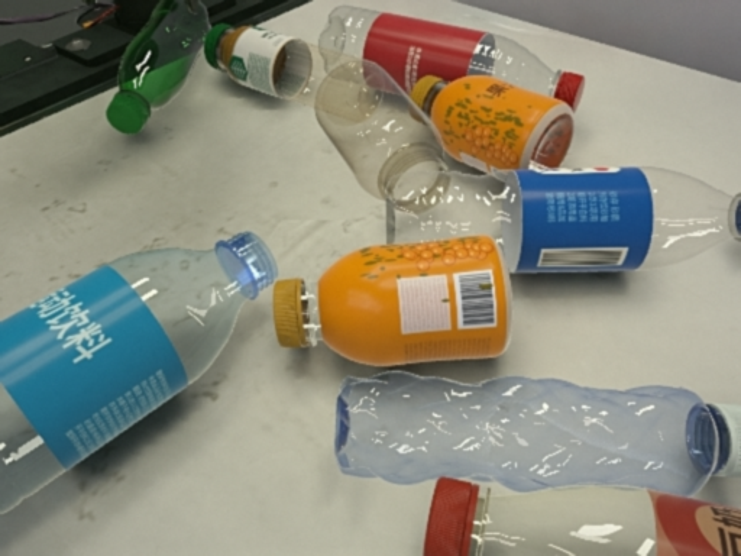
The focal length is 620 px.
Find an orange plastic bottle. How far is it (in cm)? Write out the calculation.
Position in the image: (404, 285)
Endpoints: (302, 311), (512, 293)
Size in pixels = √((512 - 302)² + (311 - 293)²) = 211 px
True size ≈ 10.4 cm
Distance from the camera = focal length · true size / size in pixels = 620 · 10.4 / 211 = 30.6 cm
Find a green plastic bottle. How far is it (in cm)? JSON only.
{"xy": [172, 32], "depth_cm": 54.3}
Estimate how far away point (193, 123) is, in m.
0.533
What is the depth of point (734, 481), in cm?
28.8
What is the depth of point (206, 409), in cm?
32.5
